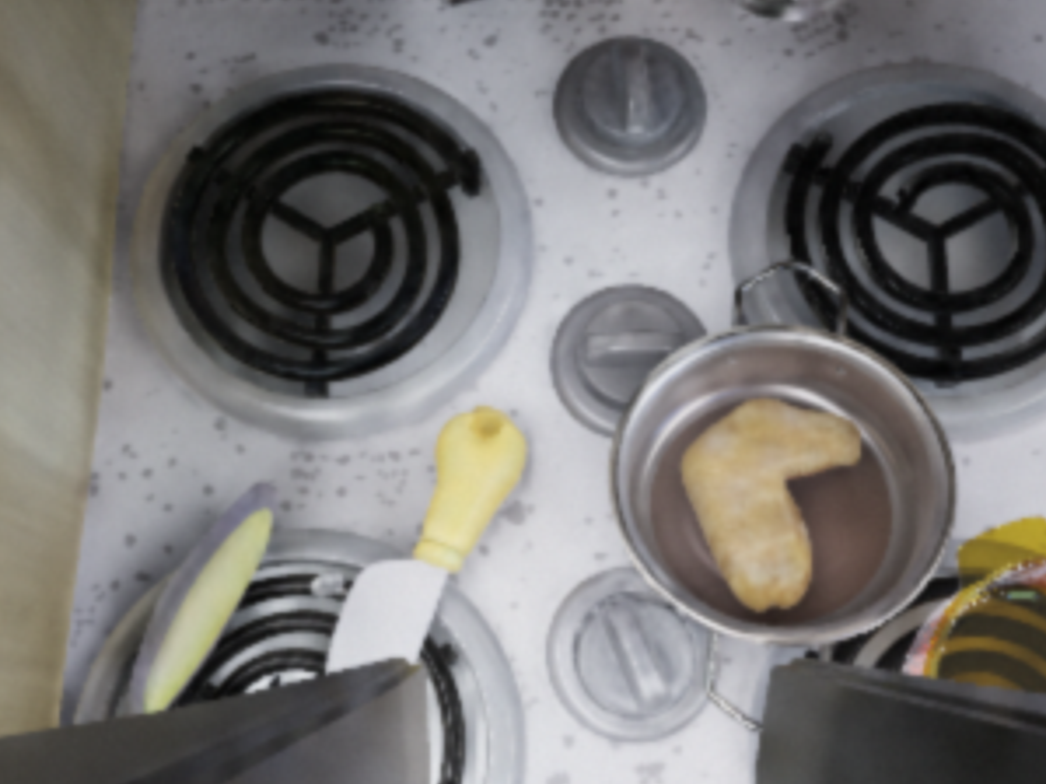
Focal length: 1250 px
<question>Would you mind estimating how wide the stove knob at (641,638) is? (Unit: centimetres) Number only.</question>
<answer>3.6</answer>
